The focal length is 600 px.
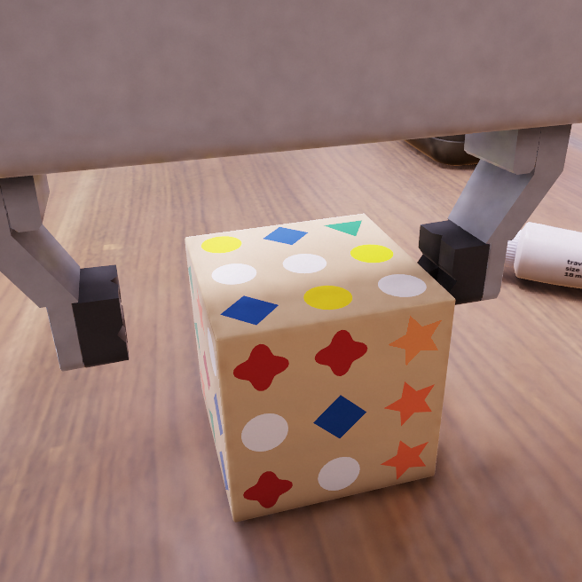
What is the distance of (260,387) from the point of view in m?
0.135

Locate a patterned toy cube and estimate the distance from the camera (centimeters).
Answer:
(282, 342), 13.1 centimeters

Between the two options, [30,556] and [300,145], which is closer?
[300,145]

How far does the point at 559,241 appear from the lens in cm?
24.4

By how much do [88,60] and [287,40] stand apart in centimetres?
3.4

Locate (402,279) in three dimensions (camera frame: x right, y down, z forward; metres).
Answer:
(0.027, -0.003, 0.147)

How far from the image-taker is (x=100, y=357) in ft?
0.425

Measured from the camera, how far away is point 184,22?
0.318 feet

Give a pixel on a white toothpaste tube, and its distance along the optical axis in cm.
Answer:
(553,244), 24.4 cm

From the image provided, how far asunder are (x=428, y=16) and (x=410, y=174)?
0.290 m

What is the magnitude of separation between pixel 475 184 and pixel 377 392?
59 millimetres

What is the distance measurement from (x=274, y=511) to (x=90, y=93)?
110 millimetres

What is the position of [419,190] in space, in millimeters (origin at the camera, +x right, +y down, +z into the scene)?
(78, -61, 365)

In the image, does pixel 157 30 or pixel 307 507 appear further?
pixel 307 507

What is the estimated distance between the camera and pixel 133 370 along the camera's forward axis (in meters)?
0.212

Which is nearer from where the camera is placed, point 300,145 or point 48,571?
point 300,145

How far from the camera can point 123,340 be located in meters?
0.130

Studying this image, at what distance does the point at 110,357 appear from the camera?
5.13 inches

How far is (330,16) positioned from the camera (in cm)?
10.3
